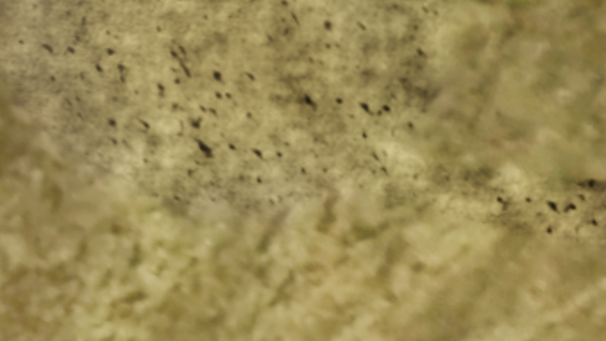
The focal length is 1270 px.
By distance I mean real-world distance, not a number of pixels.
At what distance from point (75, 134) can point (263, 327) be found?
0.418ft

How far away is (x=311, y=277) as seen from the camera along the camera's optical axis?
1.808 ft

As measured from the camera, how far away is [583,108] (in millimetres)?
501

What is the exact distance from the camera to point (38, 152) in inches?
20.16

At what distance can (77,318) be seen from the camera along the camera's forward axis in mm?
564

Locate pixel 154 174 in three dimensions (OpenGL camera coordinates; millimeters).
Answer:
(-61, -1, -519)

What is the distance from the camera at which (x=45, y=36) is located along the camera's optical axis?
48.1 cm

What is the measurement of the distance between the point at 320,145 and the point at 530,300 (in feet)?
0.41

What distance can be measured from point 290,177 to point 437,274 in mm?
82

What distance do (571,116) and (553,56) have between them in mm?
30

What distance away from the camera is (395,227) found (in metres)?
0.54

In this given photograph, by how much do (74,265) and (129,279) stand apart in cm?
2.5

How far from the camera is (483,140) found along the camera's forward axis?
510 millimetres

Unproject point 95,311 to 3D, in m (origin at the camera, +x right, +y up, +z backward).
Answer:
(-0.092, -0.063, -0.562)

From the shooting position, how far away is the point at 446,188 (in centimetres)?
52.4

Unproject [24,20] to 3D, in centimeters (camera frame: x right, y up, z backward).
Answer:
(-10.5, 5.7, -47.7)

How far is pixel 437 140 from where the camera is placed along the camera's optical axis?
510 mm

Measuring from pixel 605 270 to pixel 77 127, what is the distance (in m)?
0.23
